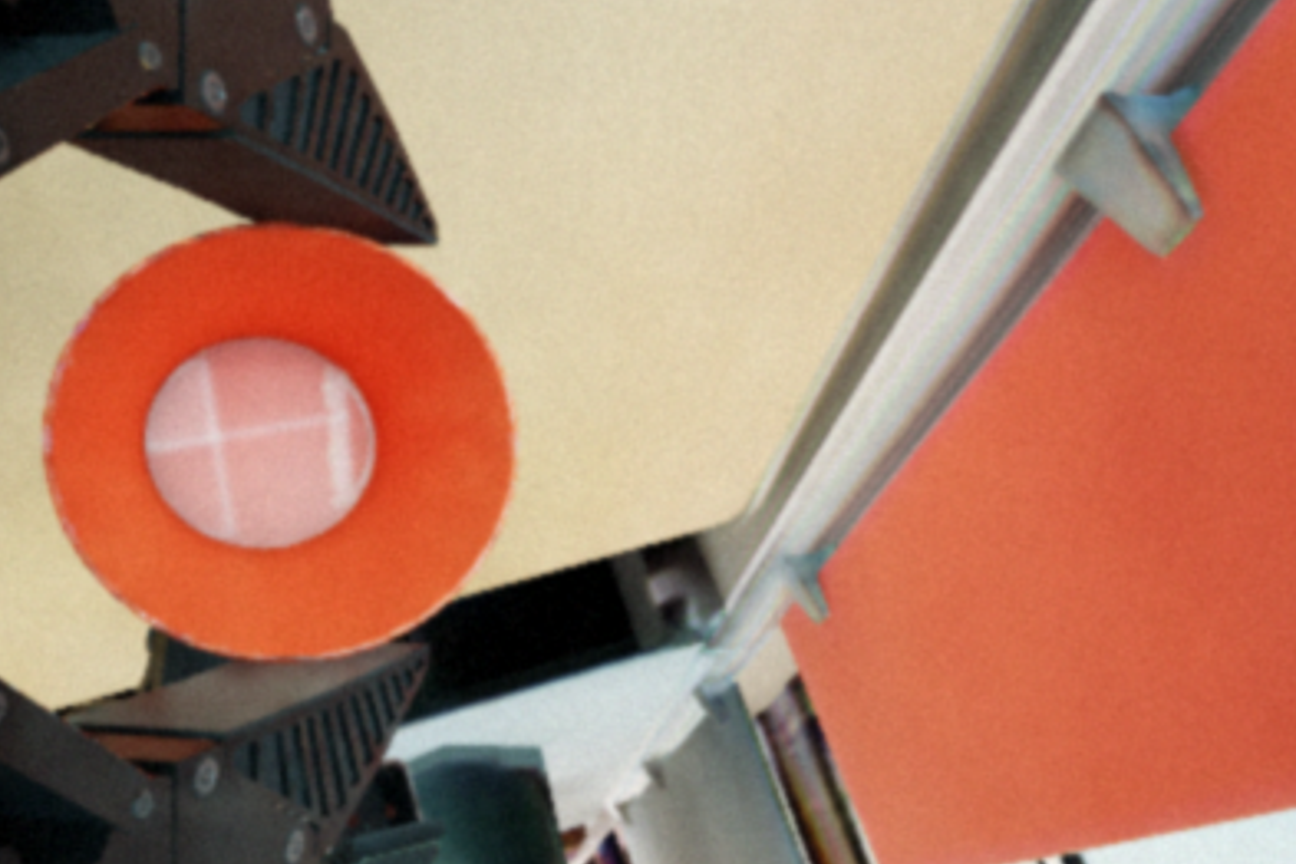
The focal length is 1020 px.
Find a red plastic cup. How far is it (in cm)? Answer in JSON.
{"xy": [179, 446], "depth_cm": 23.9}
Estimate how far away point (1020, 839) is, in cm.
78.5
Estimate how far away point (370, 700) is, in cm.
17.5
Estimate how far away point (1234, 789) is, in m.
0.555
